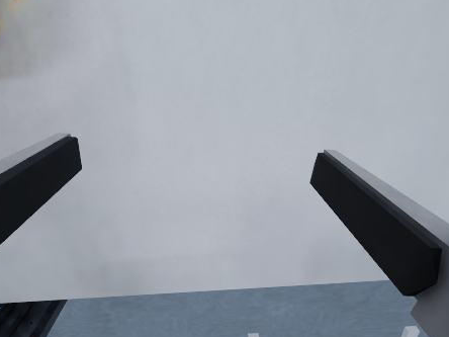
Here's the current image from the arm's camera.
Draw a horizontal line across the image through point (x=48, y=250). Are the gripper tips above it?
Yep.
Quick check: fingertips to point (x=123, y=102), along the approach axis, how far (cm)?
16.2
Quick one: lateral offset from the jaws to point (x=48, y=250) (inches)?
8.0 to the left
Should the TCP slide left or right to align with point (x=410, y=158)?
right
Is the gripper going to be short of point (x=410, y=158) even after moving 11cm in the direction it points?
Yep.
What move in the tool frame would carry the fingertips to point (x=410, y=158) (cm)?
22.6 to the right; 6.8 down; 16.0 forward
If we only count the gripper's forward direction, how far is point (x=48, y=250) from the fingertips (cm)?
16.2
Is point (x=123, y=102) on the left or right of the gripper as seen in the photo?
left
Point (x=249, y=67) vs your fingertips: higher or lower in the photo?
Higher.
